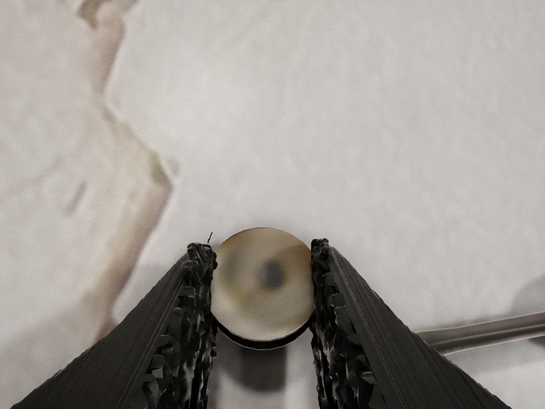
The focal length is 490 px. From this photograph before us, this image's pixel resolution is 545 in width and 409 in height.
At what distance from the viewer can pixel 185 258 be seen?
0.293 feet

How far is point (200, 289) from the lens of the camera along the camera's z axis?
0.08 meters

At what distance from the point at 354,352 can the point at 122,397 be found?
0.03m

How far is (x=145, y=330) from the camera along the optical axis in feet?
0.21

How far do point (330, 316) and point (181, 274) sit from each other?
2.6 centimetres

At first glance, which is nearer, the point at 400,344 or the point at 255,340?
the point at 400,344

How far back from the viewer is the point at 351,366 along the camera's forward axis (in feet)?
0.20

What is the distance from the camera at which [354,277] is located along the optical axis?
0.08m

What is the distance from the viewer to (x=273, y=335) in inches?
3.66

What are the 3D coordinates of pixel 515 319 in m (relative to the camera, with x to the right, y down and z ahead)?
(0.052, 0.025, 0.106)

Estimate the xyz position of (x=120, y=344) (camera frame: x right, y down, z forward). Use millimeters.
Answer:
(-19, 17, 61)

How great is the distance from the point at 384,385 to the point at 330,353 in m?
0.02

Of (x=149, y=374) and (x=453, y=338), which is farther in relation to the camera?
(x=453, y=338)

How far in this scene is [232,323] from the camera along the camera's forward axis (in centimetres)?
9.4

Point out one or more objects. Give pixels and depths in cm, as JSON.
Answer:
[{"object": "metal bobbin", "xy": [257, 288], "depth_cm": 9.7}]

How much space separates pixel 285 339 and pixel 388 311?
0.04 m

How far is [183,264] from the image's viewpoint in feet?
0.26
